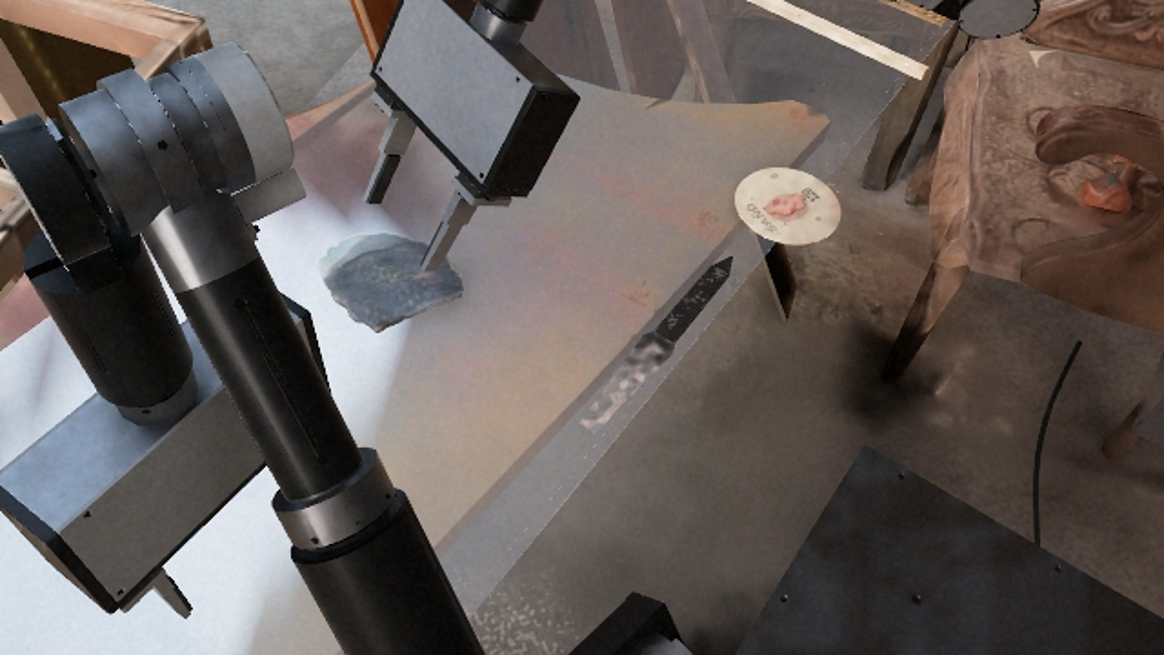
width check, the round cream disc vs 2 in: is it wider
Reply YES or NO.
YES
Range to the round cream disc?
32.6 in
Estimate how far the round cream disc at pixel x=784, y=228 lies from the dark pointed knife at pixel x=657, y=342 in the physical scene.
6.8 in
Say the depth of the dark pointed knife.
29.3 in
